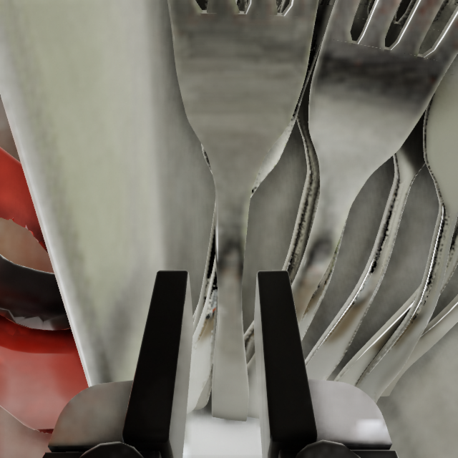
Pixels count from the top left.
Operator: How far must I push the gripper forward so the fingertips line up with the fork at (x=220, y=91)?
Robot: 0.3 in
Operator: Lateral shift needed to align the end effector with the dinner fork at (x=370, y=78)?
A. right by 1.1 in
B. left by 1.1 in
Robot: A.
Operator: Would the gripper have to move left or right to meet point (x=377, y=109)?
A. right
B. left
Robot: A.
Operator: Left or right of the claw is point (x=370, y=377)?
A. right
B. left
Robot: A.
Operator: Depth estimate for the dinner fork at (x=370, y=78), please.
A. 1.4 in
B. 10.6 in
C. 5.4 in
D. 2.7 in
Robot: D.
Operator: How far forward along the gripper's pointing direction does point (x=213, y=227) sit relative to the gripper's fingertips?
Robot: 0.5 in
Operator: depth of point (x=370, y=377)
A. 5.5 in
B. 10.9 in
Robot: A.
